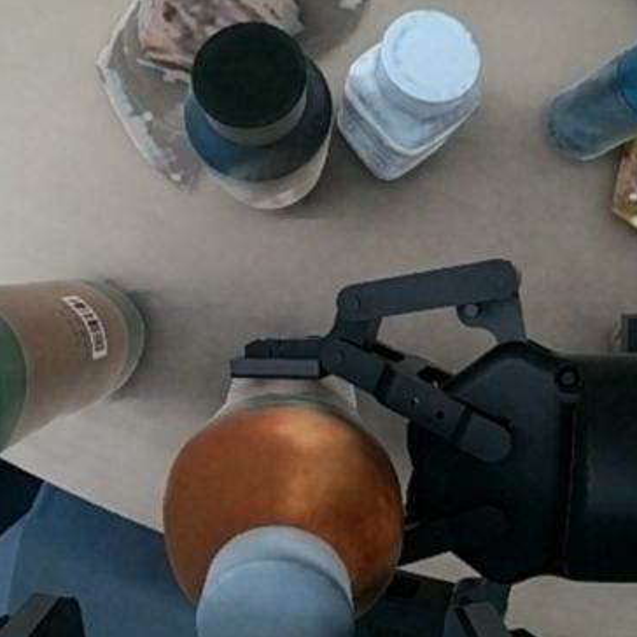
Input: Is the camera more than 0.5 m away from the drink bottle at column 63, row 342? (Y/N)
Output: N.
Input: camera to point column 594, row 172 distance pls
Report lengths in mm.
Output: 312 mm.
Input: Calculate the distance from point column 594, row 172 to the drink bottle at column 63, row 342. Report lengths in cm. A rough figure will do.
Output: 30 cm.
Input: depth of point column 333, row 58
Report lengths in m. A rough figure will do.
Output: 0.30 m.
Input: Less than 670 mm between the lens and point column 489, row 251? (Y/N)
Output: Y.
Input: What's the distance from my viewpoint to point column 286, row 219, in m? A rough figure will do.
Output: 0.31 m.
